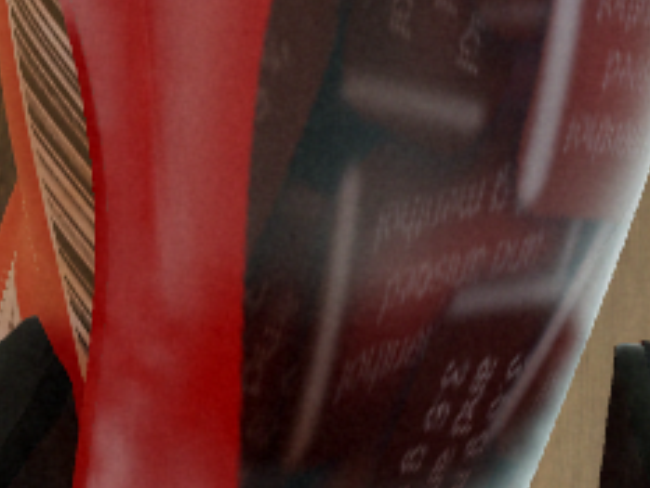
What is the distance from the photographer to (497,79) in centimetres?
8.3

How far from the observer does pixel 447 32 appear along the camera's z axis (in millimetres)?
79

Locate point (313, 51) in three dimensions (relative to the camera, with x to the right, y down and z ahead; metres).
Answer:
(0.000, -0.007, 0.070)

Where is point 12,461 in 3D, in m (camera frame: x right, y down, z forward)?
(-0.014, 0.010, 0.084)

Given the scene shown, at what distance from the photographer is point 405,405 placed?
8.4cm

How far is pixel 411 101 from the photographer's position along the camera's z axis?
0.077m

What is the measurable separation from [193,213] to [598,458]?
45.0 centimetres

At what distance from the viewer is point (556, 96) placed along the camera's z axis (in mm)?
87

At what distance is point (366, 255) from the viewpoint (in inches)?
3.00

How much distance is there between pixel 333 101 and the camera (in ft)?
0.234

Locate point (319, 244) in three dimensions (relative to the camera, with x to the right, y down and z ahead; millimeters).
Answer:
(0, 0, 72)

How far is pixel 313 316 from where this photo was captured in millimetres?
73

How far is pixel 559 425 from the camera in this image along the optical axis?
0.487 metres
